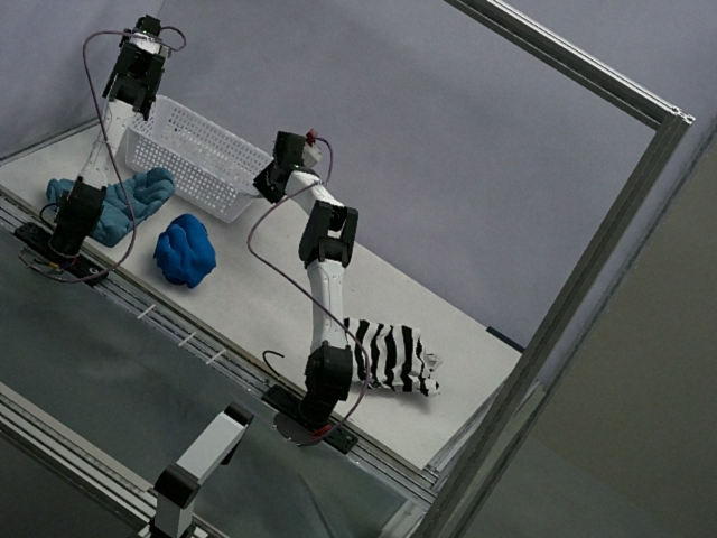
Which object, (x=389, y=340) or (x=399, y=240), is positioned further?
(x=399, y=240)

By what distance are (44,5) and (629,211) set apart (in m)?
1.438

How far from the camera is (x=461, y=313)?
14.011 feet

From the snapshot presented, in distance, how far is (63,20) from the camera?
12.833 feet

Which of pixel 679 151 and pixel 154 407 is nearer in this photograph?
pixel 154 407

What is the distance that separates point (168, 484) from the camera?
2.790 meters

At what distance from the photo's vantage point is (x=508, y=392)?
311.7cm

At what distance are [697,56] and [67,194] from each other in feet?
4.518

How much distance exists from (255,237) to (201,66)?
0.516 meters

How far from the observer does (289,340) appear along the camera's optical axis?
3816 millimetres

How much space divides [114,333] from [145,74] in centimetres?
57.5

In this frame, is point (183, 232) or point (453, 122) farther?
point (453, 122)

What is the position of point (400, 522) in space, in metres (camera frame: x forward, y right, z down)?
(3.428, 0.079, 0.474)

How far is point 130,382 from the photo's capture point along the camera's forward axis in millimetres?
3415

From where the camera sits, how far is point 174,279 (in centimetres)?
378.1

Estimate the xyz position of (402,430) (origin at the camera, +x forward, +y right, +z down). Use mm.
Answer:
(3717, 90, 328)

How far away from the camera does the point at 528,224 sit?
420.7 cm
